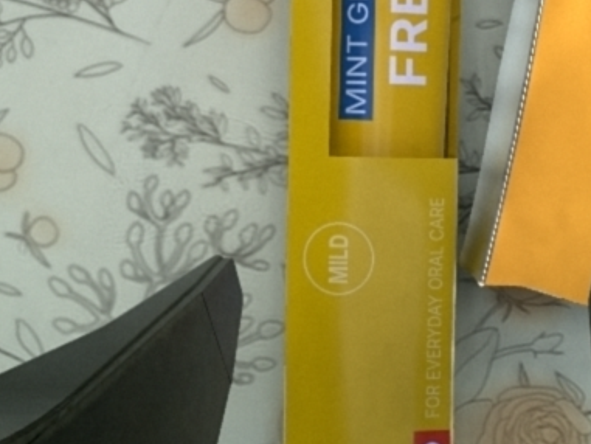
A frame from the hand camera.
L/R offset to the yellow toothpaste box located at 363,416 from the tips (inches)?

0.4 in to the left.

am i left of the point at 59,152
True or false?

False.

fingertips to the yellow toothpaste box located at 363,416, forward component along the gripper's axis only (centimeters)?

Around 0.9 cm.

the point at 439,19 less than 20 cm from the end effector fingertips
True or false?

True.

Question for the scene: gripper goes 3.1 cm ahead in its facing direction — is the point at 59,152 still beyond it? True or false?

True.

